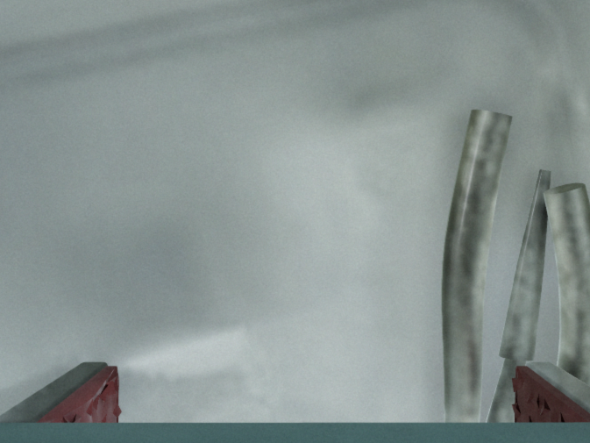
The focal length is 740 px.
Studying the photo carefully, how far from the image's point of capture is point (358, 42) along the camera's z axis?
157 mm

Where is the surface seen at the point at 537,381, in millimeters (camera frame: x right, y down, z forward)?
(44, 29, 133)

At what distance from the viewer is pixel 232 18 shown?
0.502 ft

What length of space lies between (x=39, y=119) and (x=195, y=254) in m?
0.043

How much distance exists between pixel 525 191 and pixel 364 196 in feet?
0.118

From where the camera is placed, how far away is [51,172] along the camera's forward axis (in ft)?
0.515

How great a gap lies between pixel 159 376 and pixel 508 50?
0.104 metres

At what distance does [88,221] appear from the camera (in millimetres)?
159

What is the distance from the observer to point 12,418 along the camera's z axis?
4.32 inches

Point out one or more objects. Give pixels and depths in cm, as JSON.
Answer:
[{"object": "steel forceps", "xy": [479, 155], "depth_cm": 14.7}]

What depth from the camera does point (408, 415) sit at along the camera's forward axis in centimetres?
16.8

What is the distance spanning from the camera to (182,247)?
6.32 inches

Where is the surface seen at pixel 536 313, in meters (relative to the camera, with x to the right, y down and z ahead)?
(0.053, 0.020, 0.161)

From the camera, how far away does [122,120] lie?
0.513ft

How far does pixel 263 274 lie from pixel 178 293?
0.74 inches
